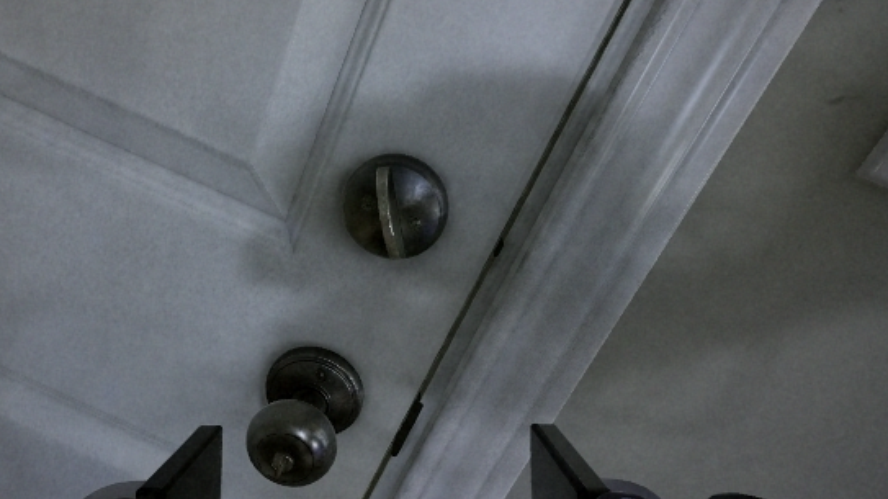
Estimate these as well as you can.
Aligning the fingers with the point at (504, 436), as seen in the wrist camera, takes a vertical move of 6.1 cm down.
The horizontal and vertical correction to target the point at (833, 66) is 21.3 cm to the right and 14.1 cm up.
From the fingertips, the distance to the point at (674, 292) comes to 20.1 cm.
